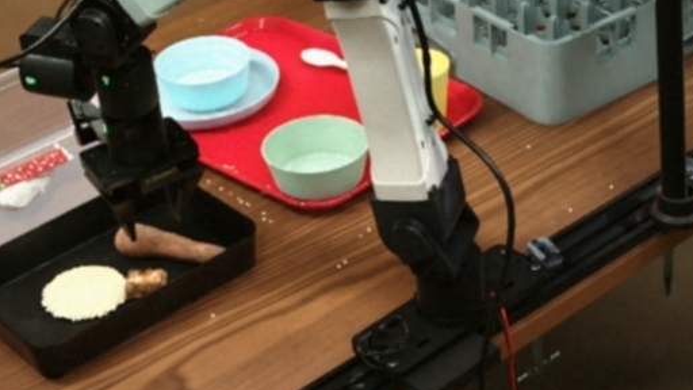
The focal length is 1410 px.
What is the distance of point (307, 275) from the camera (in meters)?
1.446

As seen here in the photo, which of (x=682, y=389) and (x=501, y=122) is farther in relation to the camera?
(x=682, y=389)

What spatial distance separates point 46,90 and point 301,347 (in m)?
0.342

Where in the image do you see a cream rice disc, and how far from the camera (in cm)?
[100, 286], 144.3 cm

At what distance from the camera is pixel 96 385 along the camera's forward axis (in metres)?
1.333

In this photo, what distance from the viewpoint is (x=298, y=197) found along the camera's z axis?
5.040 ft

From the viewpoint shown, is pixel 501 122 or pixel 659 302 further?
pixel 659 302

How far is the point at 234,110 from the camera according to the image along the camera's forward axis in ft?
5.640

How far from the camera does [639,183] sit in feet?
4.908

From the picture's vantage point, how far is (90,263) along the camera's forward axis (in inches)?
58.76

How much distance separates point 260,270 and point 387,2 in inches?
16.71

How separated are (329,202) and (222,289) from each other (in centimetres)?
15.9

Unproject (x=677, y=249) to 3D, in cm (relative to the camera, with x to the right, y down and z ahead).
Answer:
(62.5, 10.4, 268.0)

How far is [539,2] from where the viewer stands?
74.95 inches

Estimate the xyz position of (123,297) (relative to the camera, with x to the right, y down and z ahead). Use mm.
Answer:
(-227, 104, 1433)

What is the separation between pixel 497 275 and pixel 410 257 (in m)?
0.140

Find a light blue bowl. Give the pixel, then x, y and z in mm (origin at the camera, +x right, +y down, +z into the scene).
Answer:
(187, 80), at (-201, -144, 1782)

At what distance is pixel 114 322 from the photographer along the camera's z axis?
1.351 meters

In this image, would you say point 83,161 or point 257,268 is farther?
point 257,268
